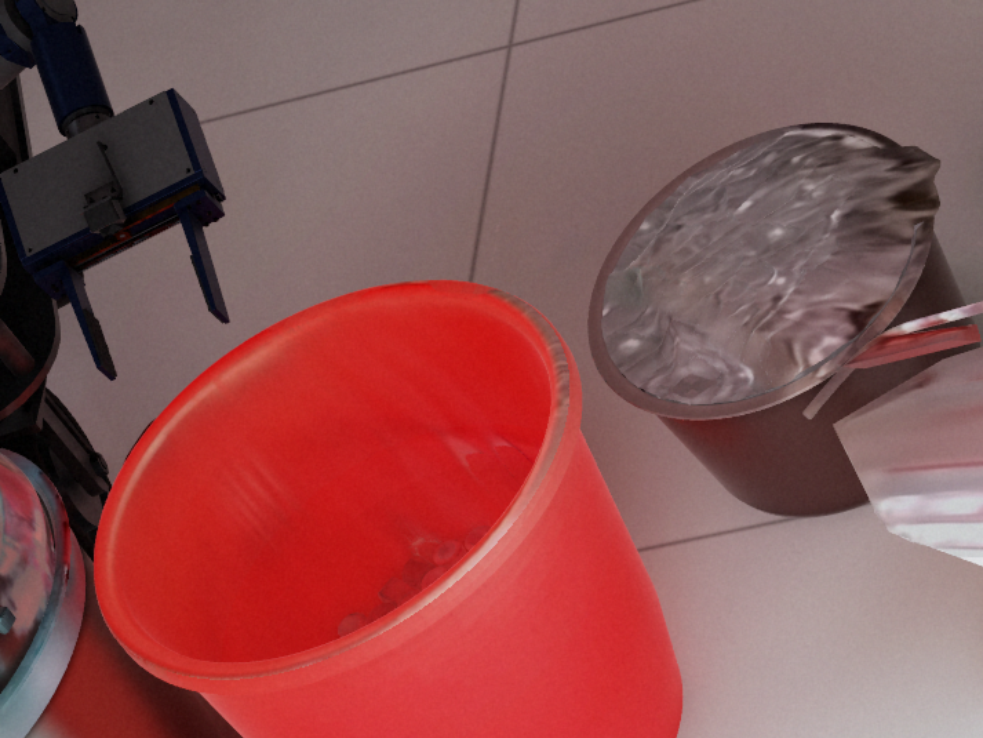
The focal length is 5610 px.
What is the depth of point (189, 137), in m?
4.153
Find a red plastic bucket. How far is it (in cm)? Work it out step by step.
Position in the image: (370, 509)
Edge pixels: (96, 537), (631, 537)
Apparent size = 631 - 96 = 535 px
Real size: about 39.6 cm
Depth = focal length * real size / apparent size = 5610 * 39.6 / 535 = 415.2 cm
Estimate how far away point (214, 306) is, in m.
4.102
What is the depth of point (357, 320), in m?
4.222
